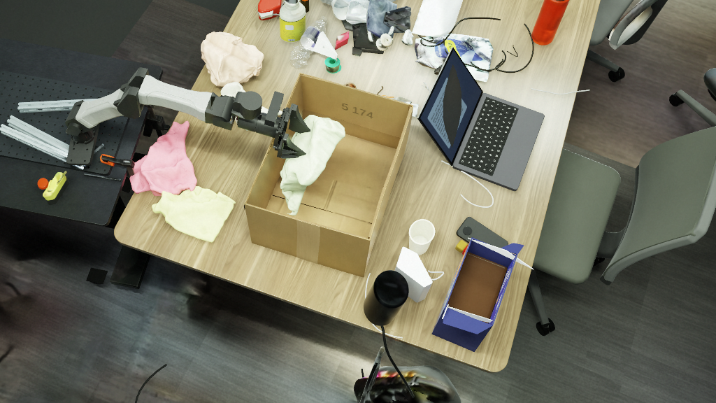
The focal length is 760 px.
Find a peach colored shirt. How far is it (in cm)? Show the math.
Position in the image: (229, 47)
Edges: (204, 61), (259, 51)
Size in the image = √((259 − 204)² + (61 − 51)²) = 56 px
True size ≈ 18.3 cm
Distance from the camera = focal length × true size ÷ size in the image = 760 × 18.3 ÷ 56 = 248.4 cm
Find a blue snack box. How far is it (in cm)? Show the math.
Position in the image: (480, 299)
Edges: (464, 347), (503, 247)
Size in the image = √((503 − 464)² + (347 − 247)²) = 107 px
True size ≈ 31.2 cm
Distance from the camera = focal length × true size ÷ size in the image = 760 × 31.2 ÷ 107 = 221.6 cm
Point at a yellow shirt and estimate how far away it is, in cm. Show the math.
Position in the image: (192, 217)
Edges: (163, 191), (222, 225)
Size in the image = √((222 − 163)² + (225 − 191)²) = 68 px
True size ≈ 21.0 cm
Distance from the camera = focal length × true size ÷ size in the image = 760 × 21.0 ÷ 68 = 234.7 cm
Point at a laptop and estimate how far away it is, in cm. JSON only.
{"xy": [475, 124], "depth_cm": 249.8}
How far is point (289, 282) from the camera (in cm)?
223.1
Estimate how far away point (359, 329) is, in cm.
288.6
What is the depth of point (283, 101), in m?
2.523
